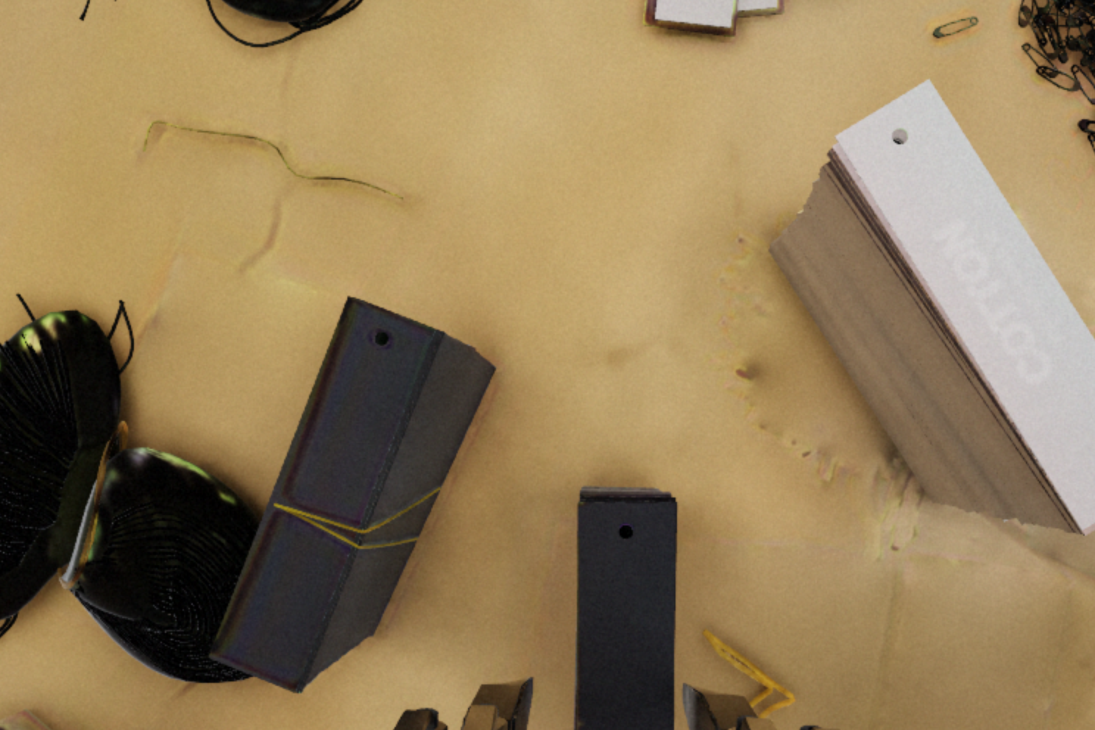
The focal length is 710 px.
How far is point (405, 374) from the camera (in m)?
0.234
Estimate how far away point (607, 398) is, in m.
0.307
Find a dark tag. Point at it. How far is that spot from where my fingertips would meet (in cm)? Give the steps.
Where the fingertips would meet: pixel (607, 689), depth: about 22.3 cm
Dark tag: pixel (627, 568), depth: about 22.8 cm
Forward = object depth - fingertip depth = 22.8 - 22.3 = 0.5 cm
Right of the fingertips: about 0.7 cm
Down from the fingertips: about -3.7 cm
Straight-line distance = sqrt(forward^2 + right^2 + down^2) = sqrt(0.5^2 + 0.7^2 + (-3.7)^2) = 3.8 cm
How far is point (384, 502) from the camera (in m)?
0.246
